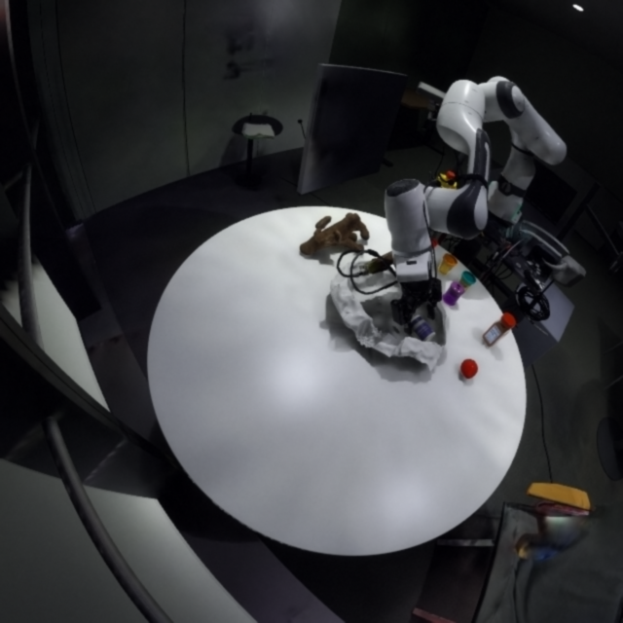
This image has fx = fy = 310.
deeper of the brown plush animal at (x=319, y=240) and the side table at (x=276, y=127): The side table.
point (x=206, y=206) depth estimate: 2.08 metres.
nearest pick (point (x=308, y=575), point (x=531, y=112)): Point (x=531, y=112).
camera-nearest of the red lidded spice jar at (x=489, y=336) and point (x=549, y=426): The red lidded spice jar at (x=489, y=336).
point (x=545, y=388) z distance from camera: 1.58 metres.
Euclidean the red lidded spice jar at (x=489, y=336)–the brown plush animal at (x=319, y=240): 0.54 metres.
